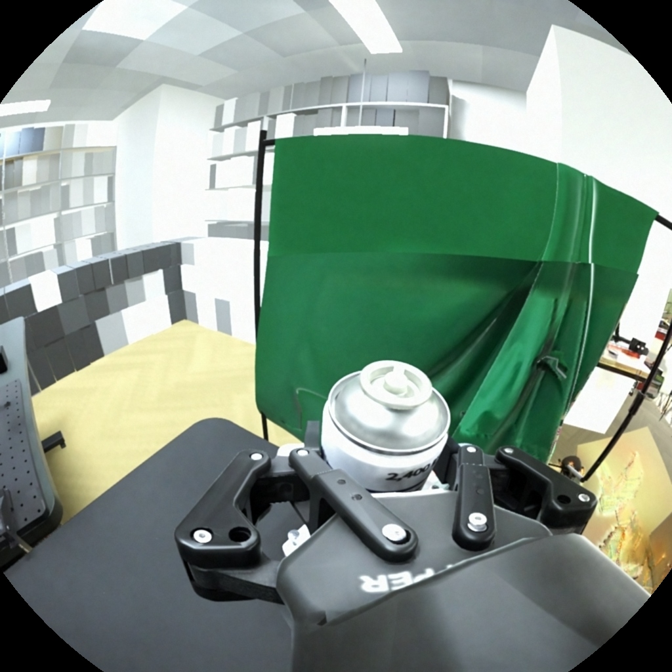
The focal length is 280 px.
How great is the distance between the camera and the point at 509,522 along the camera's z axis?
0.205 feet

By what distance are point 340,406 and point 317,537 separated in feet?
0.20

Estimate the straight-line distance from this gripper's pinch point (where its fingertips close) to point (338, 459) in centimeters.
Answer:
5.3

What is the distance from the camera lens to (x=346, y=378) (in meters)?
0.14

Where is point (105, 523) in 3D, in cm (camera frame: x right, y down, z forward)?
(-30.0, 24.3, 21.9)

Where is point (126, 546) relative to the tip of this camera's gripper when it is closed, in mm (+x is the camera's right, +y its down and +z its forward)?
(-273, 196, 43)

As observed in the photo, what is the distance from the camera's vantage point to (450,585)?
26mm

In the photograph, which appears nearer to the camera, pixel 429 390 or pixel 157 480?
pixel 429 390

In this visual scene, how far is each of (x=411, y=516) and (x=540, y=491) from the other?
0.06 meters

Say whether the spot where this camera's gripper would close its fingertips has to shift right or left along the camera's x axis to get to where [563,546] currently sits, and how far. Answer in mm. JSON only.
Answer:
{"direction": "right", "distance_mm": 16}

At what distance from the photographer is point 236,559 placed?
0.05 m

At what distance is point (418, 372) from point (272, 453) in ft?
1.12

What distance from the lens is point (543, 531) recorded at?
5.4 cm

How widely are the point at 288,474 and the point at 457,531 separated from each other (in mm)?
67

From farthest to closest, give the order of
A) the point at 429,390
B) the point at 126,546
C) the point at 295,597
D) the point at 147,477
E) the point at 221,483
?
the point at 147,477, the point at 126,546, the point at 429,390, the point at 221,483, the point at 295,597

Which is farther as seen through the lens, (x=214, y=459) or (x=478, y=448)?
(x=214, y=459)

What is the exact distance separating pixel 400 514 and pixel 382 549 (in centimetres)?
2.1

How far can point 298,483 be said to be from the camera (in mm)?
103

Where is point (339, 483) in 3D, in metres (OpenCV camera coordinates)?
(0.001, 0.047, 0.080)

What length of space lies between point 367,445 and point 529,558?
0.256ft

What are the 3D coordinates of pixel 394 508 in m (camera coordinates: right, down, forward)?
(0.019, 0.055, 0.077)

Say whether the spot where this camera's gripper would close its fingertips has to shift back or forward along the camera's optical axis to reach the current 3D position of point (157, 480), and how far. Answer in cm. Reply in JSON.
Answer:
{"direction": "forward", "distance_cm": 14.6}

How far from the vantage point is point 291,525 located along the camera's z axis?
0.944 feet

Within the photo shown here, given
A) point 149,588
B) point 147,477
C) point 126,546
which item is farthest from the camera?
point 147,477

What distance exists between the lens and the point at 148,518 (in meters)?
0.25

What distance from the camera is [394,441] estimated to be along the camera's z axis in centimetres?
10.2

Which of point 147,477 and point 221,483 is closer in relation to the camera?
point 221,483
